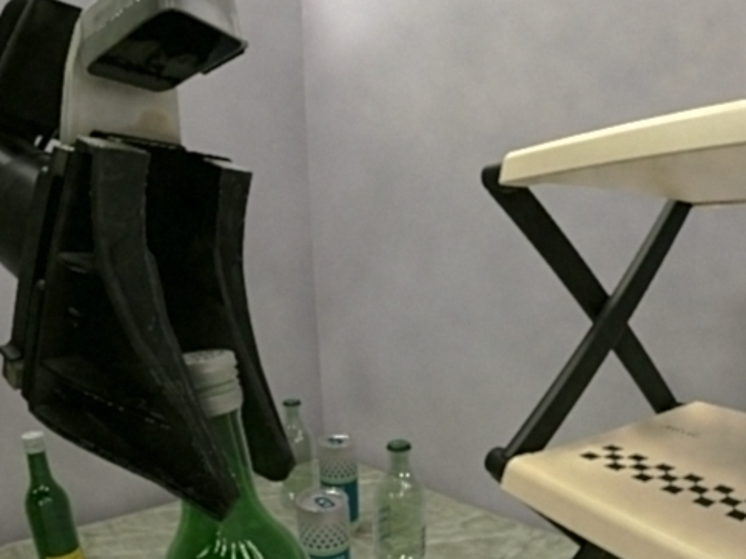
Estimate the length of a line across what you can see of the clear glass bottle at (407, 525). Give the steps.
True span ≈ 6.0 cm
Endpoints: (373, 525), (426, 525)
Apparent span = 426 − 373 = 53 px
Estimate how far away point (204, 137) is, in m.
0.818
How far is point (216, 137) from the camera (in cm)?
83.3
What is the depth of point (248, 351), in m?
0.189
